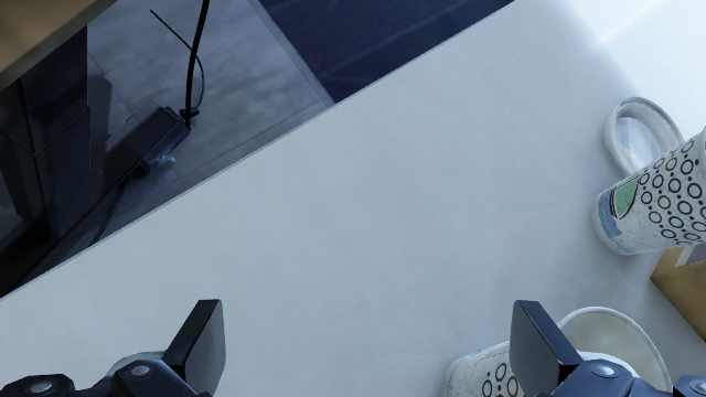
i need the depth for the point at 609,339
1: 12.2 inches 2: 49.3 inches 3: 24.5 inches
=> 1
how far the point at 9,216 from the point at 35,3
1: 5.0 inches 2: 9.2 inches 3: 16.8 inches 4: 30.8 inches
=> 4
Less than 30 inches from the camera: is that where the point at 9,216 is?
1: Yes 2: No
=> 2
